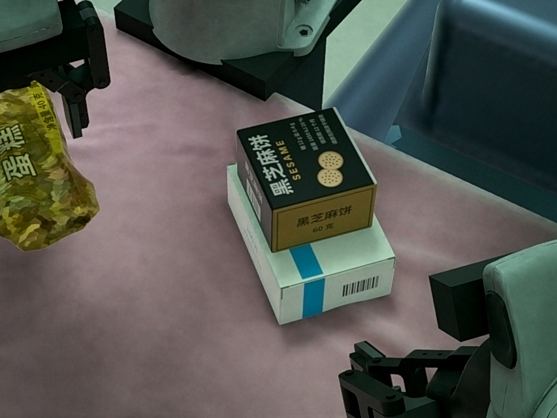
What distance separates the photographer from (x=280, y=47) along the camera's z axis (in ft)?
3.332

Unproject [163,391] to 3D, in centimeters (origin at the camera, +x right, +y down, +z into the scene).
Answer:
(-8.4, 13.4, 83.0)

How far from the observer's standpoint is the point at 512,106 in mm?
1100

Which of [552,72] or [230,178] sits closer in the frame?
[230,178]

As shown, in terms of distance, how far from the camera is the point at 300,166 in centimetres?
83.4

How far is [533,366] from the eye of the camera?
460 millimetres

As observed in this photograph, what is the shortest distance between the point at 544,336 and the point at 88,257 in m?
0.513

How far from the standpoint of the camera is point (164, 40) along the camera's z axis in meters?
1.026

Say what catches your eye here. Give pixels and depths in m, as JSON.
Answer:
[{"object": "white box", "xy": [283, 273], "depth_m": 0.839}]

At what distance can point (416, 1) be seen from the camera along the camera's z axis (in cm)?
160.8

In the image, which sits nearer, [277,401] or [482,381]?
[482,381]

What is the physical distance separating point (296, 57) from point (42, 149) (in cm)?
33.1

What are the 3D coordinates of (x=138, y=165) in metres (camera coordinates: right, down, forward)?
(-0.119, -0.037, 0.965)

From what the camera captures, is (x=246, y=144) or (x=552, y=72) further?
(x=552, y=72)

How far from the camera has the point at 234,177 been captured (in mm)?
895

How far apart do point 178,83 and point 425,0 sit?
674mm

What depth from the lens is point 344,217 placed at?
844 millimetres

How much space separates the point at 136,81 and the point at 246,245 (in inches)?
8.35
